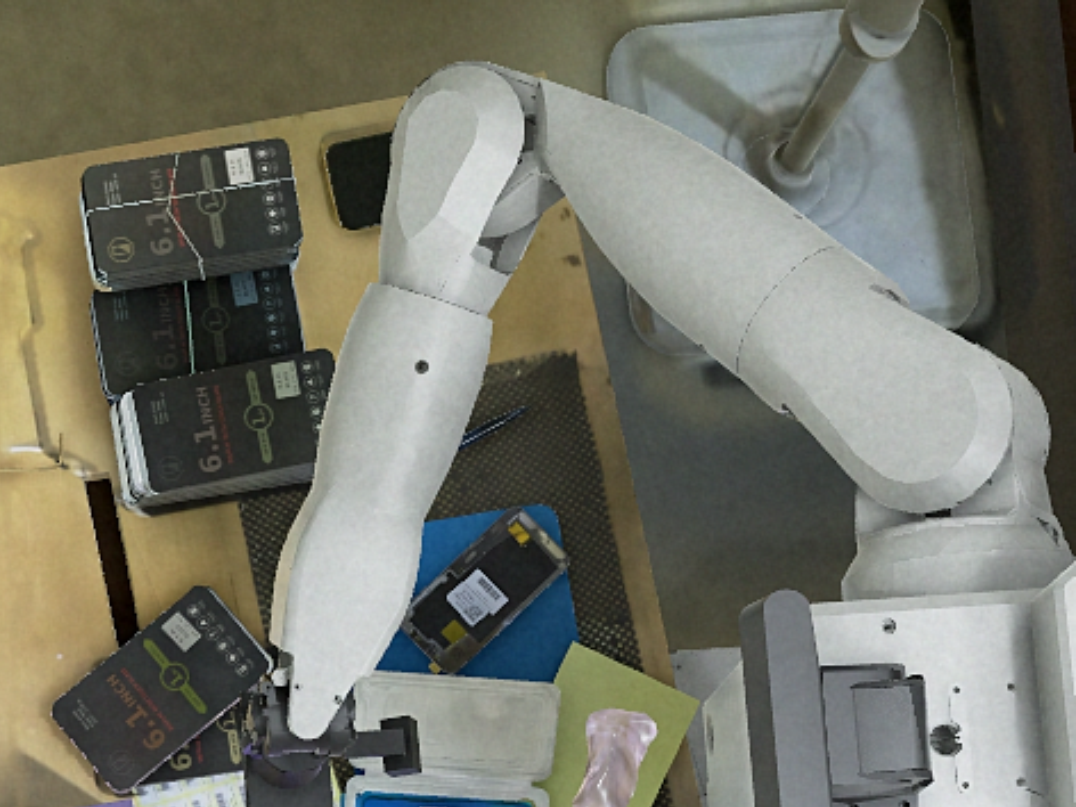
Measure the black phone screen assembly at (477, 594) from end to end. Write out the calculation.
Actual size ~ 14.5 cm
Edges: (421, 649), (544, 531)
Apparent size = sqrt((544 - 421)**2 + (649 - 531)**2) = 170 px
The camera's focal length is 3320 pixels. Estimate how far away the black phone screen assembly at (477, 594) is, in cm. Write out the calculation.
Depth = focal length * actual size / apparent size = 3320 * 14.5 / 170 = 283.2 cm
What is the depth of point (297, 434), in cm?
271.4
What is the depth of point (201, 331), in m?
2.76
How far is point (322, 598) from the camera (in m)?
2.40
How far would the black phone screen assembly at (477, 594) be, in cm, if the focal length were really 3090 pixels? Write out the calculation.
Depth = focal length * actual size / apparent size = 3090 * 14.5 / 170 = 263.6 cm
